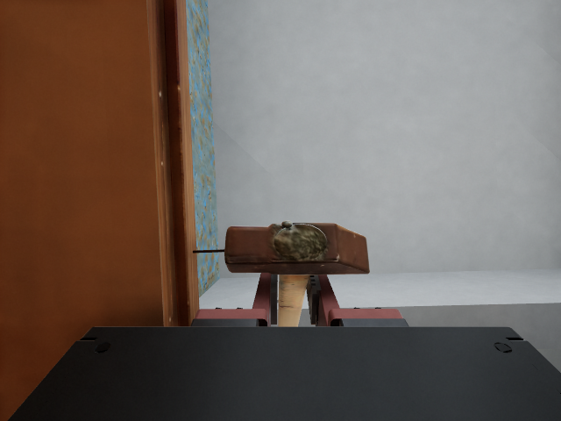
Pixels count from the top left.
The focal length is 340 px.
In this picture, how far from the camera is the wooden trim strip at (183, 162), in mm? Spell it out. Answer: One hundred forty-nine millimetres
Distance to the hammer at (337, 253) exceeds distance to pixel (428, 418) by how much, in mm? Spell it out. Answer: Seventy millimetres
How far is pixel (389, 368) from me, looking through this camera, in mm? Spell it out. Answer: Ninety-three millimetres
What distance separates pixel (58, 382) from the camera, in mm? Spell it out. Answer: Eighty-eight millimetres
Quick one: depth of pixel (297, 414), in mm? Spell it out. Answer: Seventy-nine millimetres
For this image, determine the depth of pixel (107, 133). Measure in mm. Spell it out. Answer: One hundred thirty-eight millimetres
